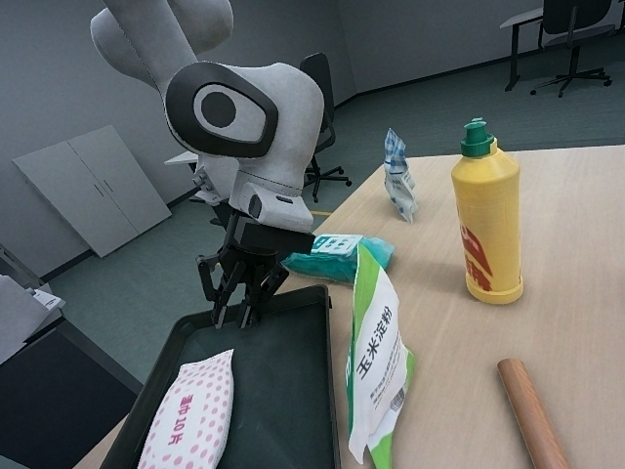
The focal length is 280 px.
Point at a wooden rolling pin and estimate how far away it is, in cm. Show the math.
Pixel: (532, 416)
Edges: (518, 423), (545, 410)
Size in pixels = √((545 - 518)² + (423 - 410)²) = 30 px
Real size ≈ 2.6 cm
Distance = focal length · real size / size in pixels = 280 · 2.6 / 30 = 24.3 cm
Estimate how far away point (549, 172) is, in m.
0.564
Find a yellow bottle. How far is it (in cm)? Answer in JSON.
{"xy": [480, 180], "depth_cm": 27.3}
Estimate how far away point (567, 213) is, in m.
0.455
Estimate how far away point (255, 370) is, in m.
0.392
